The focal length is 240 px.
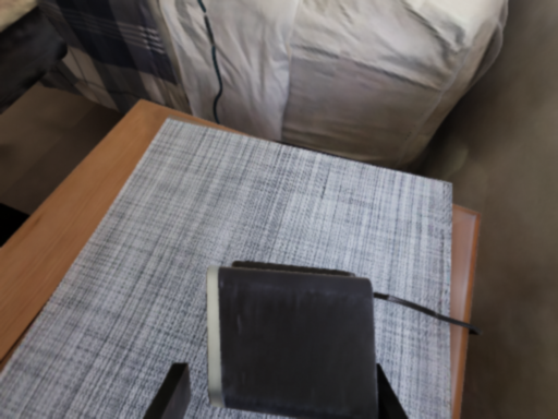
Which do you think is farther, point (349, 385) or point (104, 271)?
point (104, 271)

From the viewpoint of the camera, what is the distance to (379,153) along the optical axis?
20.41 inches

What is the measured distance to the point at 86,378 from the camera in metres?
0.189

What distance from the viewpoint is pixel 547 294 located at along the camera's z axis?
23.4 centimetres

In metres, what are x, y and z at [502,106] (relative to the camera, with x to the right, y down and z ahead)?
(0.409, -0.188, 0.446)

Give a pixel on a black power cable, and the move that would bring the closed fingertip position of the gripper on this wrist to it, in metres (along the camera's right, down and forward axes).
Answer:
[378, 296], offset (0.072, -0.020, 0.041)

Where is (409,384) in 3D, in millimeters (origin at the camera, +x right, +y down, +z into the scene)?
(97, 130, 181)

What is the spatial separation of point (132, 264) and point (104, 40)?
1.914 ft

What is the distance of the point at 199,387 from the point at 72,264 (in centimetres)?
16.1

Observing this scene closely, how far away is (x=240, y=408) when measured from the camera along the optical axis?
0.102m

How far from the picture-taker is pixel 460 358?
18.9 cm

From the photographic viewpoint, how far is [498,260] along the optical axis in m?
0.312

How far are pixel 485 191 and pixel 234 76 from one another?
1.594ft

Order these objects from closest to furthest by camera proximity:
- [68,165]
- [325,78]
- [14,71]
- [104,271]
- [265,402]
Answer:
[265,402] → [104,271] → [14,71] → [325,78] → [68,165]

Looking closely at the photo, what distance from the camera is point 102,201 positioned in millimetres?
255

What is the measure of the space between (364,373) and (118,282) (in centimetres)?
21.6

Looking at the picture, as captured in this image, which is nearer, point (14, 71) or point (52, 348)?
point (52, 348)

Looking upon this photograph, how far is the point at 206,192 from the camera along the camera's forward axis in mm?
257

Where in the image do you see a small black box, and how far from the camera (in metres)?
(308, 345), 0.107 metres
